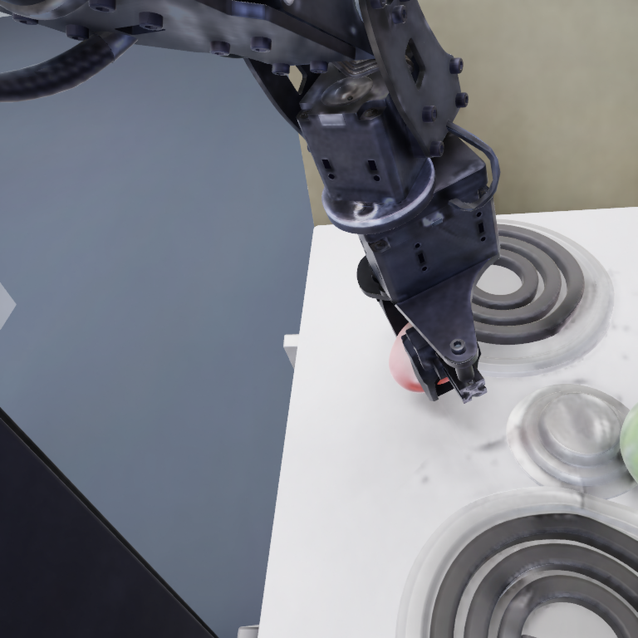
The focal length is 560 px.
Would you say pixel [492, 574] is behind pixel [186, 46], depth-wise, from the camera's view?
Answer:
Yes.
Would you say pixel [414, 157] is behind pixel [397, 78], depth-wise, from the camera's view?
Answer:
Yes.
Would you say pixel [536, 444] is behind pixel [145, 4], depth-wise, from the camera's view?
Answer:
Yes.
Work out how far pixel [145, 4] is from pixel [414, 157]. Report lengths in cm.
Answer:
9.6
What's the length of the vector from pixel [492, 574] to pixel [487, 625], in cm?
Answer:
1.8
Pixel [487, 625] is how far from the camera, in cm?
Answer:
20.1
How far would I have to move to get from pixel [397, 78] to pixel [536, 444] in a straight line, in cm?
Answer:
17.8
